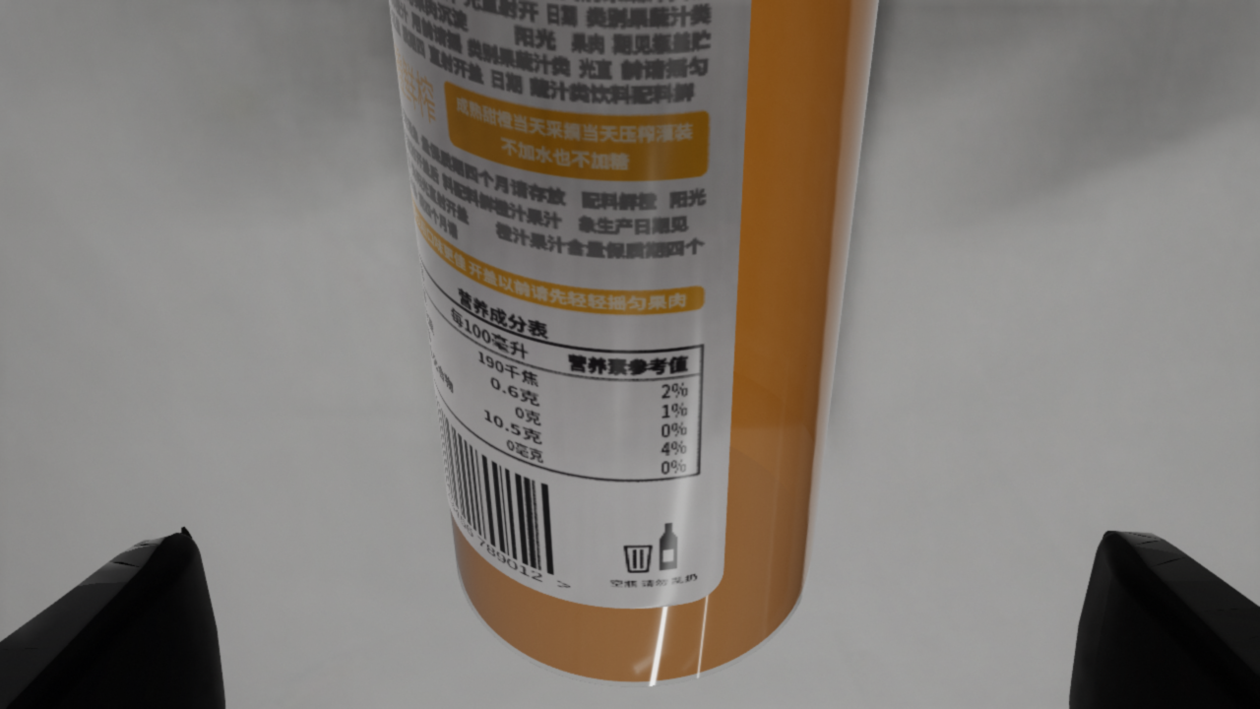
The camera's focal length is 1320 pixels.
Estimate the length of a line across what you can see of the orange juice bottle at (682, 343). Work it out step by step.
Actual span ≈ 4.9 cm
Edges: (429, 343), (837, 343)
Span in the image = 837 - 429 = 408 px
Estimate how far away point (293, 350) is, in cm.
21.6
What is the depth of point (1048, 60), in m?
0.172
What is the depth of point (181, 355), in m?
0.219
